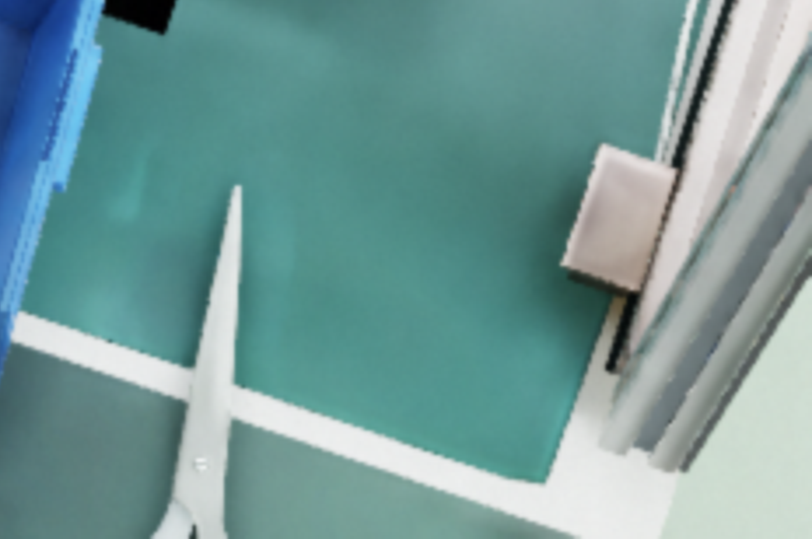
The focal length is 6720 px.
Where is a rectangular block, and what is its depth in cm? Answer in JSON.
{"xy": [621, 232], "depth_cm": 180.5}
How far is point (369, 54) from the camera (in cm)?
183.1
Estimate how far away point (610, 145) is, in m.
1.827
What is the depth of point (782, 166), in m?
1.561
